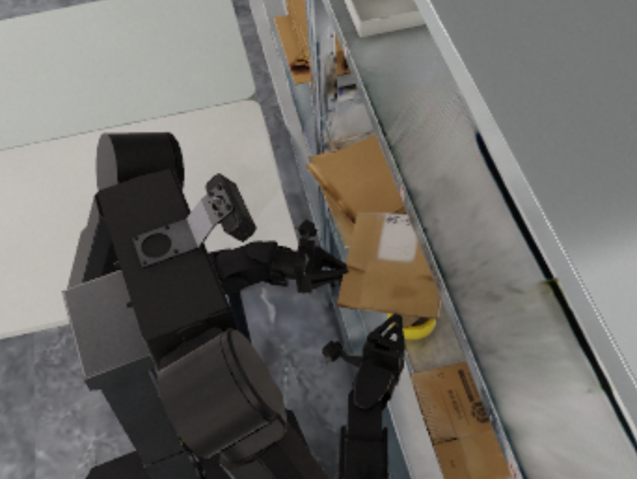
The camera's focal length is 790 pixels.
Operator: Not the pixel distance, the real one: how far is point (209, 325) from point (200, 17) in m?
Robot: 1.69 metres.
Operator: What's the camera's distance to point (449, 200) in m?
Robot: 1.26 metres.
Operator: Find the real distance, not the image one, between point (449, 200) and point (429, 472). Report lengths in m.
Robot: 0.81 metres.
Operator: Measure how far point (455, 342) and point (222, 440) are from each other. Report lengths in m.
Robot: 0.74 metres.
Operator: Checking: how far is point (429, 472) from my camera right now in m?
Robot: 1.82 metres.
